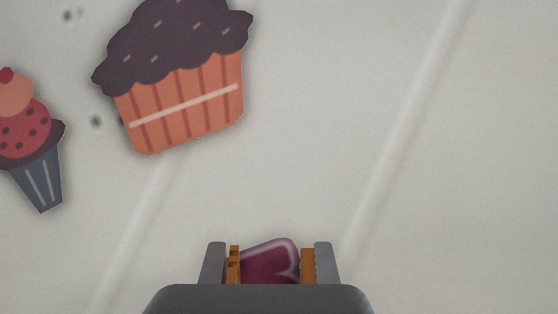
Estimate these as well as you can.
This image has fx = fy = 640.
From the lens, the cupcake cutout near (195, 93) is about 191 millimeters away.
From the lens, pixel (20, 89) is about 199 millimeters away.
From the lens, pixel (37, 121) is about 197 millimeters away.
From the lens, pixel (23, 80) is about 200 millimeters away.
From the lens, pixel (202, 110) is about 190 millimeters away.
